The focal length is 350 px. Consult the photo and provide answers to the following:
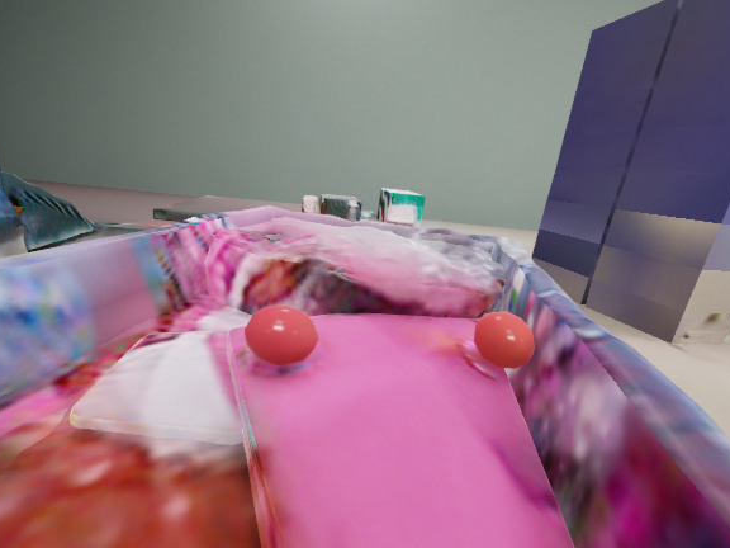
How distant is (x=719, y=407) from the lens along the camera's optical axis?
878mm

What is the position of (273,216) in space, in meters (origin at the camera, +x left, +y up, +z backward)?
(0.095, 0.058, -0.346)

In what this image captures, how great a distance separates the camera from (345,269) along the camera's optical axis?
0.204 metres

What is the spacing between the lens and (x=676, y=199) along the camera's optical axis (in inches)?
48.96

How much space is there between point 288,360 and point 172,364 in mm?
63

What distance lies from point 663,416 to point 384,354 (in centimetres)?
9.2

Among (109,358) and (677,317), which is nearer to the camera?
(109,358)

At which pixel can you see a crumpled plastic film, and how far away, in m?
[463,284], 0.225 m

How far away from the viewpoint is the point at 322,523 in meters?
0.082

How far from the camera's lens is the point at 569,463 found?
120mm

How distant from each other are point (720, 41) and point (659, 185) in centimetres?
42.1

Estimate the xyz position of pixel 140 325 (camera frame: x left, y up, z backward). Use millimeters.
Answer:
(139, -31, -202)

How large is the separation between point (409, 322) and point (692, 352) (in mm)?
1418

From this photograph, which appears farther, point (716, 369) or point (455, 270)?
point (716, 369)

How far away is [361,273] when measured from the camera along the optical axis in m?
0.210

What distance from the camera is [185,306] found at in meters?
0.236

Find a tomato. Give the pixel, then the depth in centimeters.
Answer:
(294, 334), 13.0 centimeters

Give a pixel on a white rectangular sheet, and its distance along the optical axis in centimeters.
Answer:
(162,395), 13.5 centimeters

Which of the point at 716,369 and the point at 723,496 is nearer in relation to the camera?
the point at 723,496

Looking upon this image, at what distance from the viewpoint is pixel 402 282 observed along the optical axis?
0.211 m
